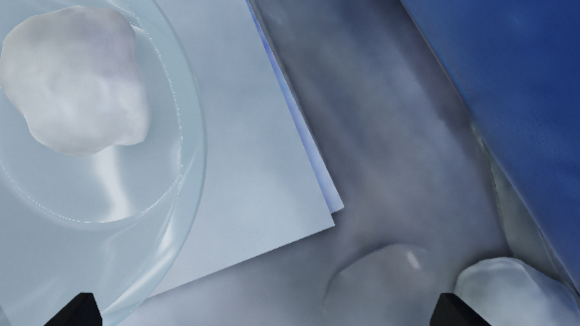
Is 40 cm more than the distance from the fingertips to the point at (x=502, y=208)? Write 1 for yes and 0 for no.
1
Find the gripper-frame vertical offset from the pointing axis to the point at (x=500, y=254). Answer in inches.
5 down
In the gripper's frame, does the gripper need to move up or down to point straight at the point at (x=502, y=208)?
down
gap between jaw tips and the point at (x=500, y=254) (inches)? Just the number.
10
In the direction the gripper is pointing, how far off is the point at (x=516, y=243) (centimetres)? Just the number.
14
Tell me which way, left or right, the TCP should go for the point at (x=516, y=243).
right
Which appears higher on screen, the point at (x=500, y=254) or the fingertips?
the point at (x=500, y=254)
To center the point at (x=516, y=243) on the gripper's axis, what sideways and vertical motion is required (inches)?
8 right / 5 down
